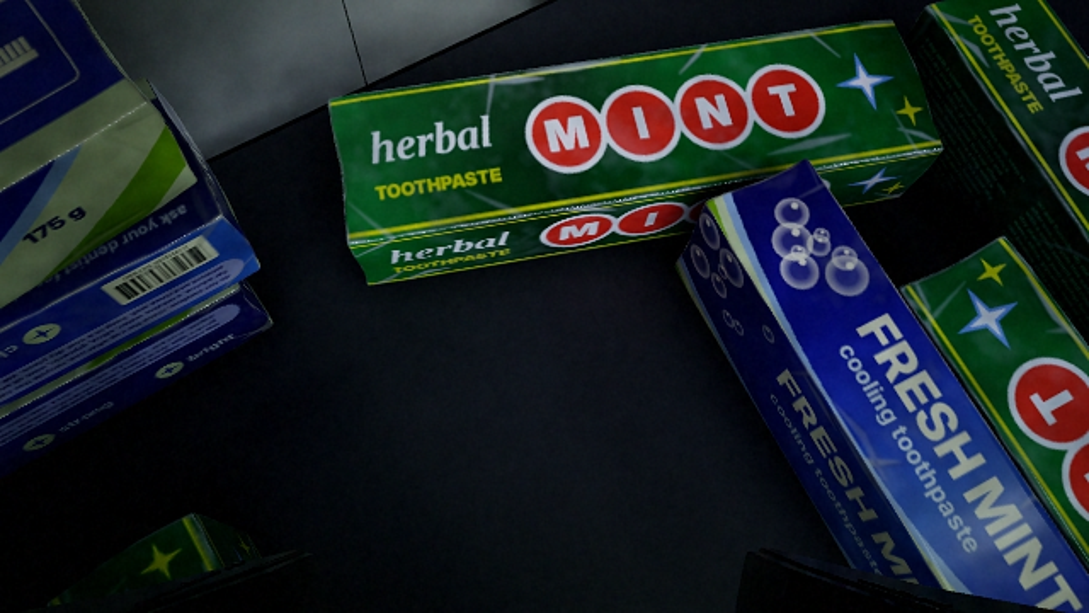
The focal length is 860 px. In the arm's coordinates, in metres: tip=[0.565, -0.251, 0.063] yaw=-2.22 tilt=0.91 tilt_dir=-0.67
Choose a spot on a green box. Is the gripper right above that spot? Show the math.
Green box: pixel (1018, 395)
Spot straight below the gripper: (527, 593)
Error right in the image ~ 0.129 m
Error up in the image ~ 0.047 m
Image right, in the arm's axes = (cos(yaw), sin(yaw)) = (cos(-2.22), sin(-2.22)) = (-0.605, -0.797)
Image up, in the arm's axes = (-sin(yaw), cos(yaw)) = (0.797, -0.605)
Move = error right * image right + error up * image up = 0.129 * (-0.605, -0.797) + 0.047 * (0.797, -0.605) = (-0.041, -0.131) m
Goal = tip + move = (0.565, -0.251) + (-0.041, -0.131) = (0.524, -0.382) m
Distance to move = sqrt((-0.041)**2 + (-0.131)**2) = 0.137 m
Lined up (within 0.02 m)? 0.137 >= 0.02, so no
